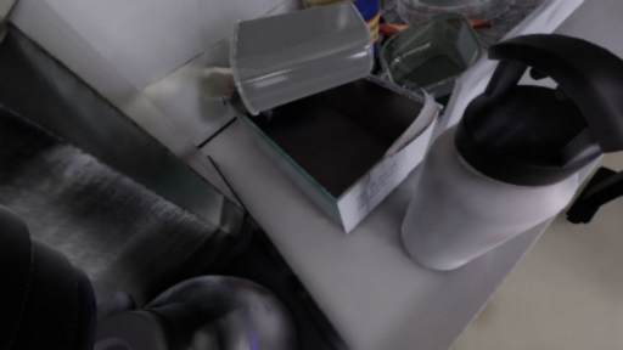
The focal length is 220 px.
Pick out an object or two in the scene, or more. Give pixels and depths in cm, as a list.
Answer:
- clear plastic tub [273,46]: 30.1 cm
- white water bottle [455,224]: 17.3 cm
- open box [361,137]: 44.1 cm

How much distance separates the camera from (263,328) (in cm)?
20.5

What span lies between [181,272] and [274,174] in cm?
22.5

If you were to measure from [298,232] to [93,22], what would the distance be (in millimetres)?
478

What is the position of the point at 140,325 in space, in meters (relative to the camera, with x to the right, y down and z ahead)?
(-0.117, 0.103, 0.151)

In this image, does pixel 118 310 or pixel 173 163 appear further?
pixel 173 163

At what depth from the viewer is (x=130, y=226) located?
211mm

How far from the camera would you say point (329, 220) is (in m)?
0.37

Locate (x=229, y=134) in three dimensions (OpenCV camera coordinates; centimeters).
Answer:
(-20.4, -10.1, 54.6)

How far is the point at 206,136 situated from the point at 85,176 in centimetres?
42.2

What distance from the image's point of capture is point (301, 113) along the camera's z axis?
520 mm

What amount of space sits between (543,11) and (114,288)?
2.224 ft

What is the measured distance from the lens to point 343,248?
0.34m

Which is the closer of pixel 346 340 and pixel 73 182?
pixel 73 182

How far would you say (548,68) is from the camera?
0.10 metres

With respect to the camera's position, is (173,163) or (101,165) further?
(173,163)

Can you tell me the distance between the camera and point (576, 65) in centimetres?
9.3

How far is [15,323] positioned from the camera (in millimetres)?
67
